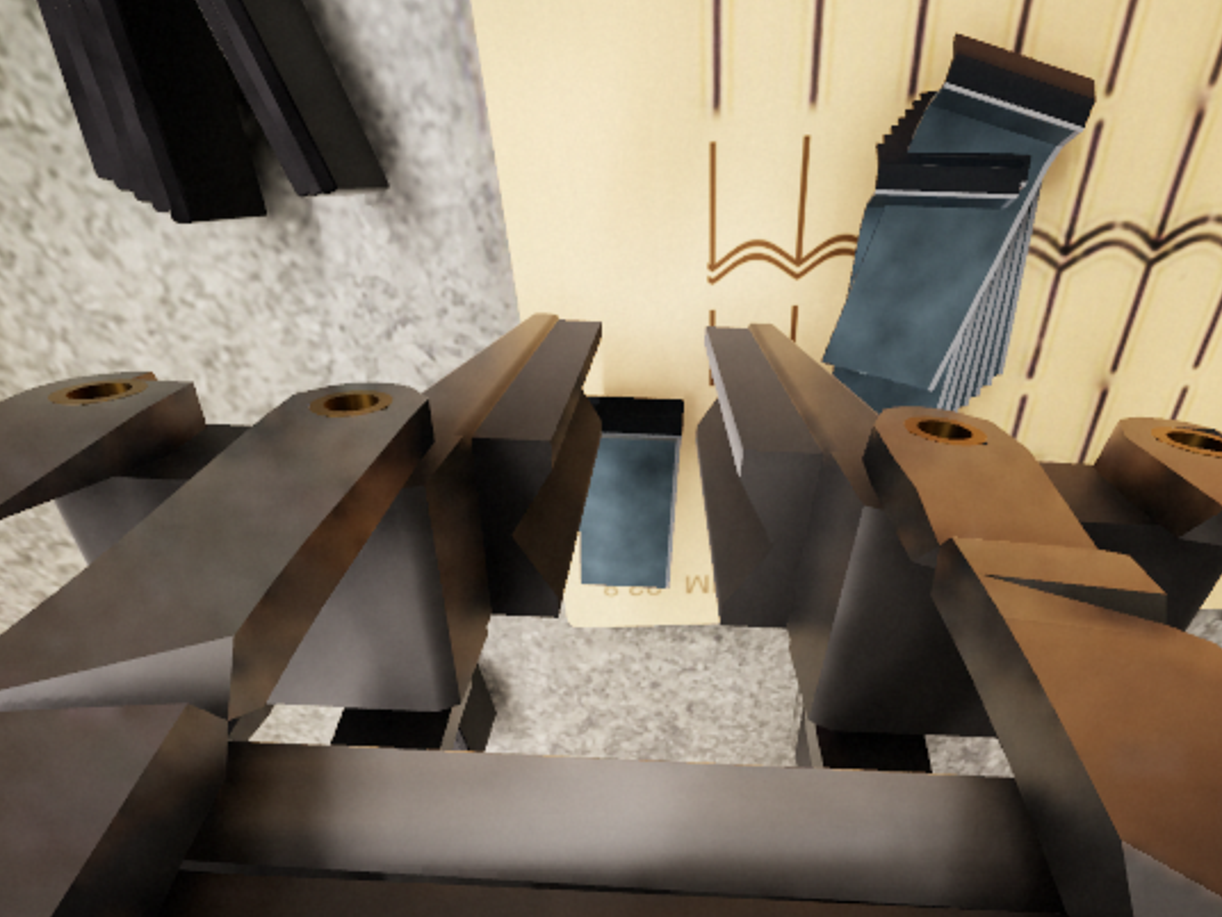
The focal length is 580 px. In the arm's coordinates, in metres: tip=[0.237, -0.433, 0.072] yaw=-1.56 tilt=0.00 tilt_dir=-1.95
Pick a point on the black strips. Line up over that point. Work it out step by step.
Black strips: at (106, 42)
Going straight down, the gripper lands at: (652, 353)
Offset right in the image ≈ -0.092 m
Offset up in the image ≈ 0.049 m
Image right, in the arm's axes = (cos(yaw), sin(yaw)) = (cos(-1.56), sin(-1.56)) = (0.011, -1.000)
Image up, in the arm's axes = (-sin(yaw), cos(yaw)) = (1.000, 0.011)
Move = offset right × image right + offset up × image up = -0.092 × (0.011, -1.000) + 0.049 × (1.000, 0.011) = (0.048, 0.093) m
New position = tip + move = (0.237, -0.433) + (0.048, 0.093) = (0.285, -0.340) m
Distance to move = √(0.048² + 0.093²) = 0.105 m
Lined up to begin with (within 0.02 m)? 0.105 ≥ 0.02, so no
